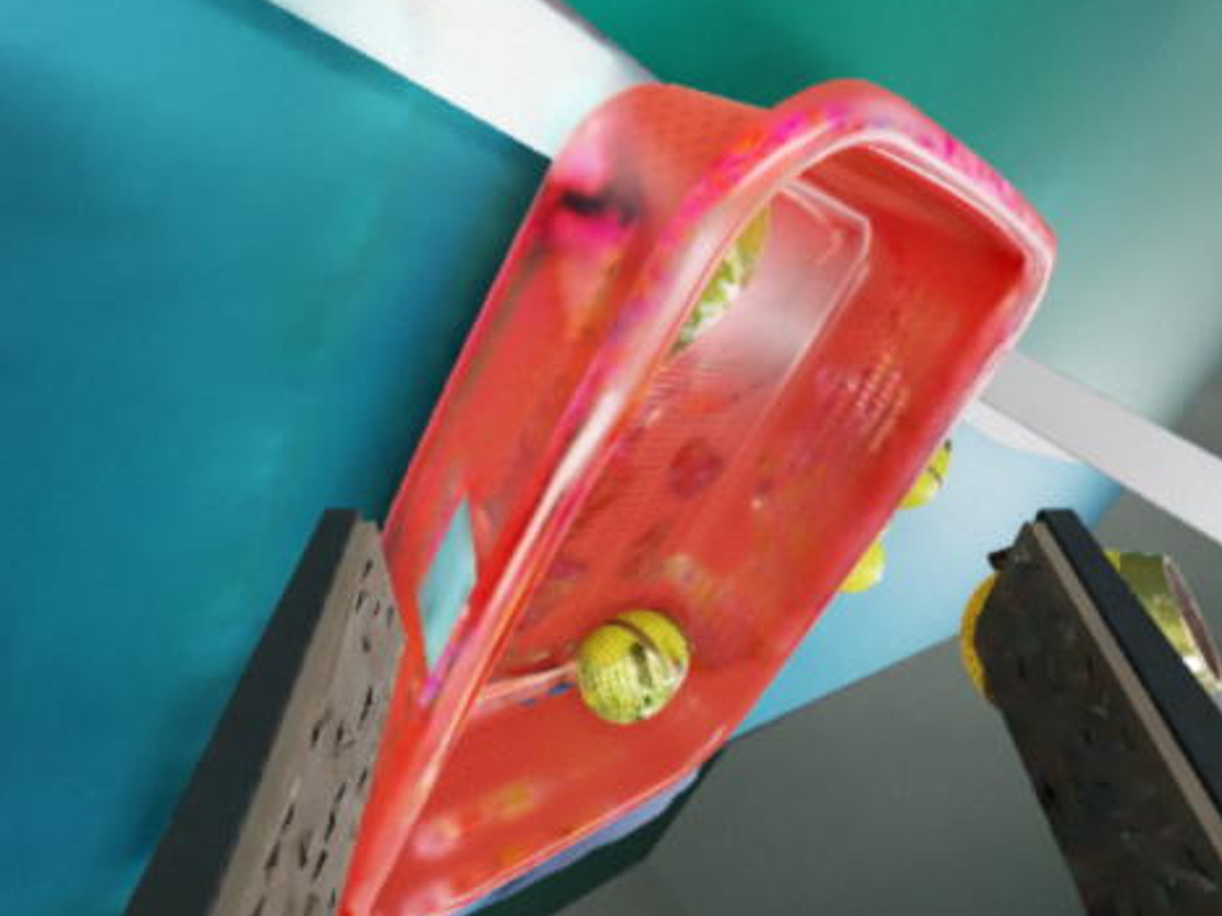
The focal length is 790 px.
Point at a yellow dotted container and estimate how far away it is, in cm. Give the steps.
Pixel: (634, 671)
Edge pixels: (589, 708), (680, 617)
Apparent size = sqrt((680 - 589)^2 + (708 - 617)^2) = 129 px
Actual size ≈ 7.0 cm
Distance from the camera = focal length * actual size / apparent size = 790 * 7.0 / 129 = 42.9 cm
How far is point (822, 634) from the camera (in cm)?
82.1
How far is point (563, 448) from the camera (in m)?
0.190
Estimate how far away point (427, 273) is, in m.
0.238
